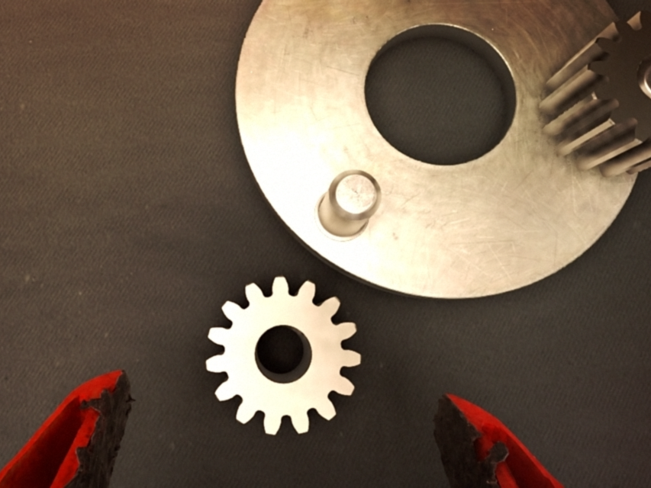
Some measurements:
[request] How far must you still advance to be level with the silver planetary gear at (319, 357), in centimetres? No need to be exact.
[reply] 3 cm
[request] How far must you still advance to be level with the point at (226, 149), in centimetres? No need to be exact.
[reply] 8 cm
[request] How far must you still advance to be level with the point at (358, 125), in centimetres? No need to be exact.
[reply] 8 cm
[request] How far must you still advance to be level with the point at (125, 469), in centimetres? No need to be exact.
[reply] 3 cm
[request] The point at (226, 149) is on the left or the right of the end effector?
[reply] left
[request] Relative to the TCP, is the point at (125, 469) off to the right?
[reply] no
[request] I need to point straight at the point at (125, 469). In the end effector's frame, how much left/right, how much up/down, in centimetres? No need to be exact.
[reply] left 5 cm; down 5 cm
